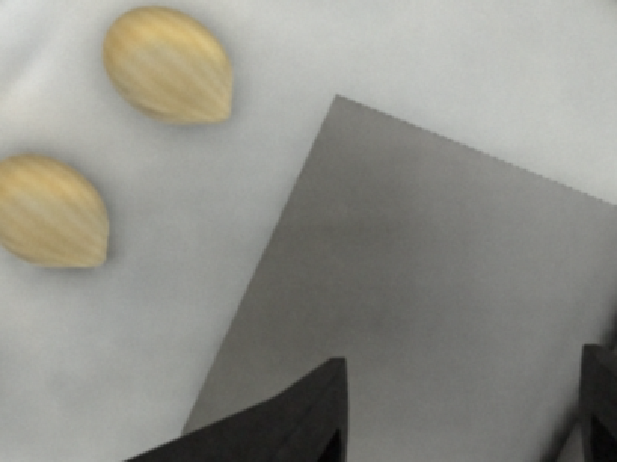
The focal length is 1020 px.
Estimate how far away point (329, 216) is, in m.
0.29
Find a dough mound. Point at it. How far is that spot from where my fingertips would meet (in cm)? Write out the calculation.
Where the fingertips would meet: pixel (463, 381), depth ≈ 19.0 cm
Dough mound: pixel (73, 233), depth ≈ 27.1 cm
Forward = object depth − fingertip depth = 27.1 − 19.0 = 8.1 cm
Right of the fingertips ≈ -10.2 cm
Down from the fingertips ≈ -2.8 cm
Distance = √(forward² + right² + down²) = √(8.1² + (-10.2)² + (-2.8)²) = 13.3 cm
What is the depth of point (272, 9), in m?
0.27
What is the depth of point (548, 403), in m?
0.31
